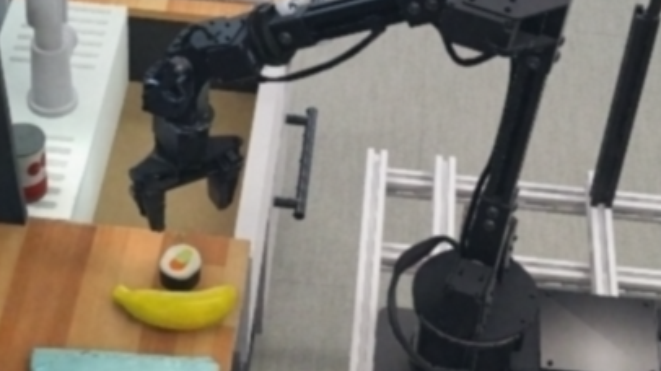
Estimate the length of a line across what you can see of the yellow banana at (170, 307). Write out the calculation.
Actual span: about 8.8 cm
Opposite edges: (127, 308), (232, 306)
Apparent span = sqrt((232 - 127)^2 + (308 - 306)^2) = 105 px
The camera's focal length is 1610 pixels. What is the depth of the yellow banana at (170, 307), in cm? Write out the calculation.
Distance = focal length * actual span / apparent span = 1610 * 8.8 / 105 = 134.9 cm
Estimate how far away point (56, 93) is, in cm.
152.3
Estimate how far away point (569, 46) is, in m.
2.523
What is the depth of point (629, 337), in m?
1.270
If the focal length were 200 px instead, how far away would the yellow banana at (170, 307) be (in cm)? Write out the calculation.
Distance = focal length * actual span / apparent span = 200 * 8.8 / 105 = 16.8 cm
